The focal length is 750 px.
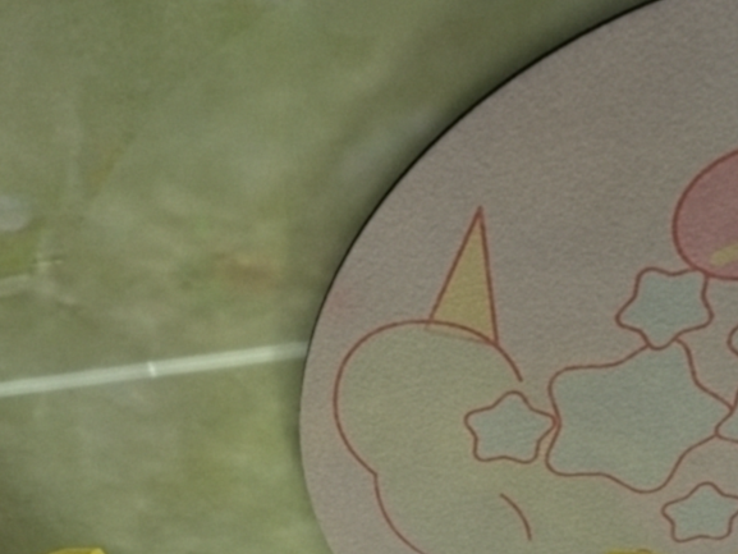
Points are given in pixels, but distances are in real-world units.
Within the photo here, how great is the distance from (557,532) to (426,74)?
3.99 inches

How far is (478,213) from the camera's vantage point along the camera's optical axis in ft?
0.428

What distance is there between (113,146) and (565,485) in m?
0.111

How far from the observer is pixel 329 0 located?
0.120 meters

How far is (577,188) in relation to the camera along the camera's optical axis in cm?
12.8

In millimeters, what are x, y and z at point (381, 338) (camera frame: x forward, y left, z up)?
(142, -2, -12)

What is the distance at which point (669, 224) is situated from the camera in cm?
13.0

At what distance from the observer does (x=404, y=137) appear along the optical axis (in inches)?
5.07

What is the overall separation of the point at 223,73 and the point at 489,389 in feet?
0.247

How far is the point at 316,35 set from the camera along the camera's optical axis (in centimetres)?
12.2

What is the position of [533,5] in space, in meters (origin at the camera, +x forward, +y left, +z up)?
(0.120, -0.025, 0.040)

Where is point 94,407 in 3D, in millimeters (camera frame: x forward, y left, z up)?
(156, 59, -28)

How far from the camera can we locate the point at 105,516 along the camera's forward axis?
0.557 feet

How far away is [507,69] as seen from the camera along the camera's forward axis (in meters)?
0.124

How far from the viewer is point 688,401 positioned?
14.6cm
